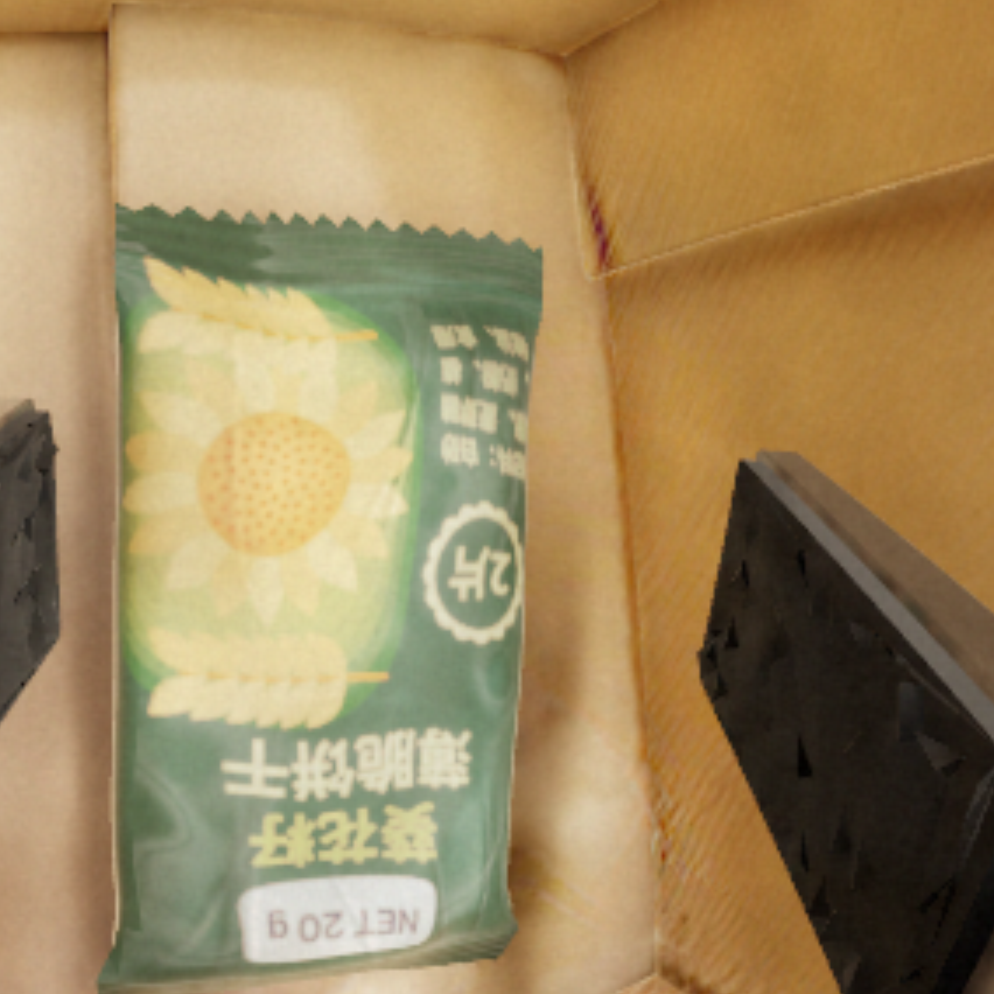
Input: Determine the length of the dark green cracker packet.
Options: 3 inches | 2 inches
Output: 3 inches
